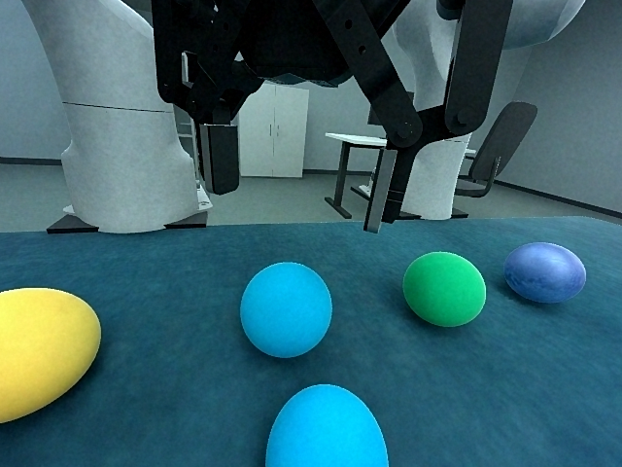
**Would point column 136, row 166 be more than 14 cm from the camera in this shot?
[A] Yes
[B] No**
[A] Yes

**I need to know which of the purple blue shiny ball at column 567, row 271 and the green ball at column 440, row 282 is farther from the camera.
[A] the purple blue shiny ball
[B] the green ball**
[A] the purple blue shiny ball

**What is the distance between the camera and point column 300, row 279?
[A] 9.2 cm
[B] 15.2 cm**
[B] 15.2 cm

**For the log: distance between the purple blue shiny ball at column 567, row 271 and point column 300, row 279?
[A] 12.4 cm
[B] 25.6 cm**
[B] 25.6 cm

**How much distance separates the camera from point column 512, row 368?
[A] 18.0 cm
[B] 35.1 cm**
[A] 18.0 cm

